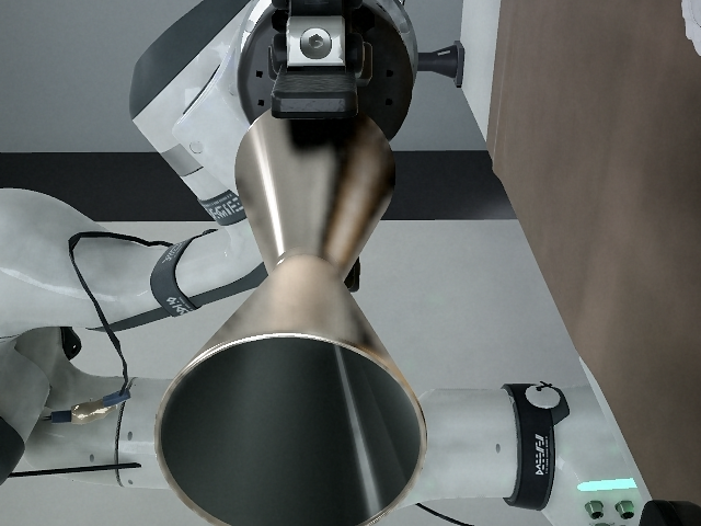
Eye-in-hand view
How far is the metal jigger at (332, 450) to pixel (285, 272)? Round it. 3 cm.
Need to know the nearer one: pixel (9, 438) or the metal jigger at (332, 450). The metal jigger at (332, 450).
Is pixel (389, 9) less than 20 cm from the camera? No.
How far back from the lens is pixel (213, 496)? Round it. 11 cm.
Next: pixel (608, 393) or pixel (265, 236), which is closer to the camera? Pixel (265, 236).
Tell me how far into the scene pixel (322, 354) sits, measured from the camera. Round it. 14 cm.
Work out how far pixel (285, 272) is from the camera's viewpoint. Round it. 13 cm.
